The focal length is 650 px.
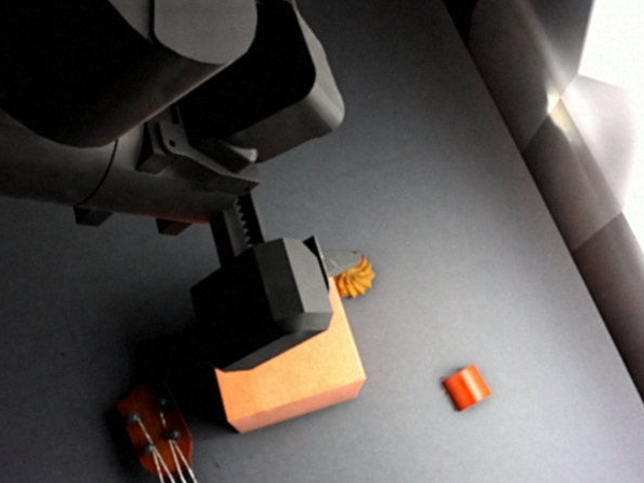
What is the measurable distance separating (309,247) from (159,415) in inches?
11.60

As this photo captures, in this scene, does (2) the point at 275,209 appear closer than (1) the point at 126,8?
No

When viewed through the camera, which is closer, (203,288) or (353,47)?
(203,288)

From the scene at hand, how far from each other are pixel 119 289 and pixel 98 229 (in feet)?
0.207

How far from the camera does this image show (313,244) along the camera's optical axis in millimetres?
287

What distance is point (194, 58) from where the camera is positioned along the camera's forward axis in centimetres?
16.6

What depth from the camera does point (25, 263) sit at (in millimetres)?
586

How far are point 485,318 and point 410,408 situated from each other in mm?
106

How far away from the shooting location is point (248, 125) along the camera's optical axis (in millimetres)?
242

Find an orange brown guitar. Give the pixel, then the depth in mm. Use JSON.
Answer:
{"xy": [149, 410], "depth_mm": 521}

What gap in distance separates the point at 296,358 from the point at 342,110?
0.244 m

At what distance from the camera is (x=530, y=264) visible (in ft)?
1.966

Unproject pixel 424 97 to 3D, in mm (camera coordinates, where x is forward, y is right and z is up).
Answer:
(660, 104, 147)

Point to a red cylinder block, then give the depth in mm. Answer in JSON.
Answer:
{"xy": [460, 388], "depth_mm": 543}

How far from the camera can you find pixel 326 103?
248 millimetres

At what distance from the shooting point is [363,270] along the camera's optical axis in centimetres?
57.6

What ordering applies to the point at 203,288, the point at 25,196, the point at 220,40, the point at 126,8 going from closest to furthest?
the point at 126,8, the point at 220,40, the point at 25,196, the point at 203,288

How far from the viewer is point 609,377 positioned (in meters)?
0.564

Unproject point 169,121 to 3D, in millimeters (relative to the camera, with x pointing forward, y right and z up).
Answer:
(255, -60, 47)
